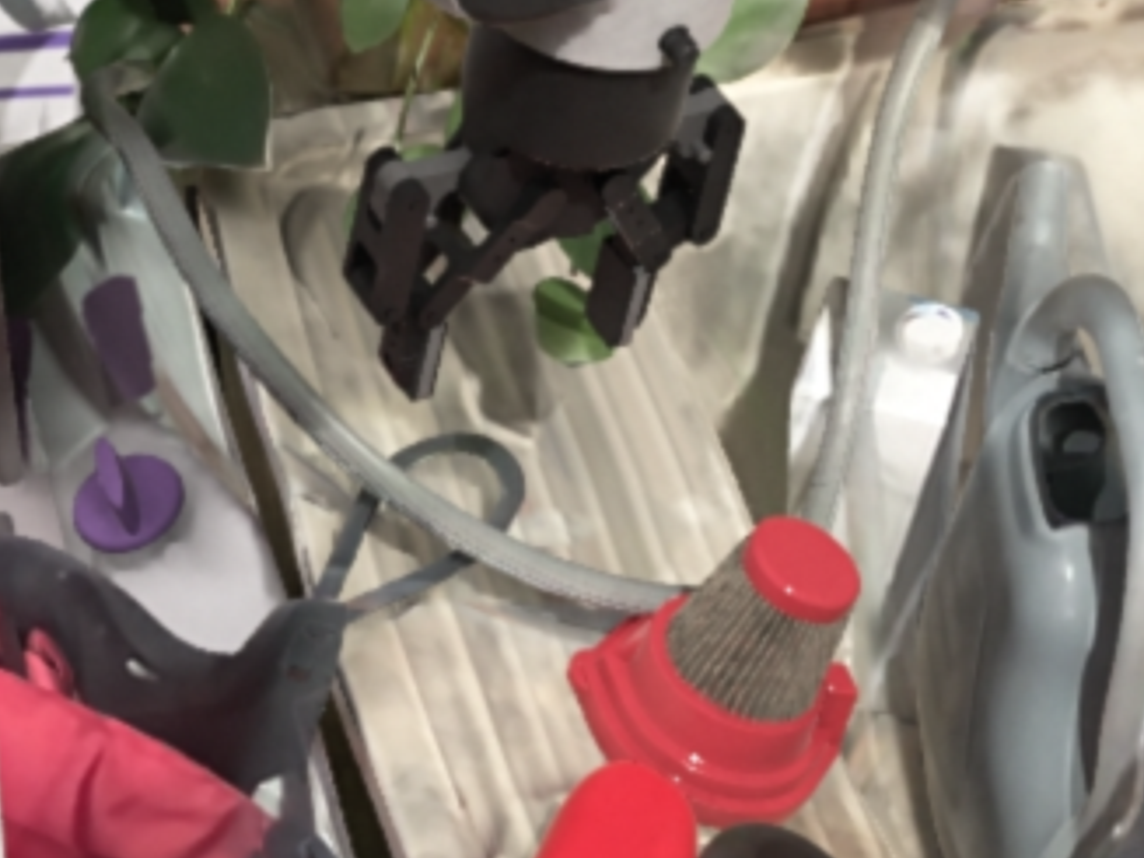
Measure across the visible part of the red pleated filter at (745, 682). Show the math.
True size ≈ 9.3 cm
Edges: (684, 595), (818, 785)
Size in pixels = sqrt((818 - 684)^2 + (785 - 595)^2) = 232 px
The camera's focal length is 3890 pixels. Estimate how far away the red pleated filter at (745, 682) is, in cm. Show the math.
Depth = focal length * true size / size in pixels = 3890 * 9.3 / 232 = 155.9 cm
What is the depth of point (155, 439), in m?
1.659
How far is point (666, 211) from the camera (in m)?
1.361
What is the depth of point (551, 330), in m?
1.530
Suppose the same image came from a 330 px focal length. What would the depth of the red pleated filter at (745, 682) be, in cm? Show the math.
Depth = focal length * true size / size in pixels = 330 * 9.3 / 232 = 13.2 cm
